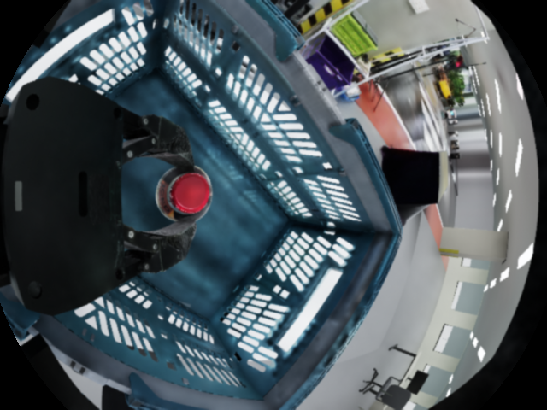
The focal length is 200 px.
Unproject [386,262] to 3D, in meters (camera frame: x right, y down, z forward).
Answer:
(0.139, 0.071, 0.212)

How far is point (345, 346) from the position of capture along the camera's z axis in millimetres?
175

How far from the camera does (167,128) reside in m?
0.123

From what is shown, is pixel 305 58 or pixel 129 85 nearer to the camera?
pixel 129 85

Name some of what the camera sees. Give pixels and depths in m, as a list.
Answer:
- dark teal crate [232, 235]: 0.360 m
- green crate [350, 30]: 0.936 m

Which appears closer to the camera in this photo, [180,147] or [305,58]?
[180,147]

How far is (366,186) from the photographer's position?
20.9 cm

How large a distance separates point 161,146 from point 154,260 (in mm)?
76

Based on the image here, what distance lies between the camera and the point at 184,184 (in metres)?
0.164

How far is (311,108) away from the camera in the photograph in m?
0.174

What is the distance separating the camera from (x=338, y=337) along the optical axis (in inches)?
7.04

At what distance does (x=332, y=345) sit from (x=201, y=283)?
0.249 meters

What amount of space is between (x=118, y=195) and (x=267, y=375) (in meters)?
0.259

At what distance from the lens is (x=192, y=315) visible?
0.300 meters

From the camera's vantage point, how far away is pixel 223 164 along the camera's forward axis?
34.5 centimetres

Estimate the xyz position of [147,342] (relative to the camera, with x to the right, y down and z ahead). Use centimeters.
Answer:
(-24.4, 26.7, 26.7)

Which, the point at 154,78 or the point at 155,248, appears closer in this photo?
the point at 155,248

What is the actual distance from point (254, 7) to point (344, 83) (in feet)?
4.640
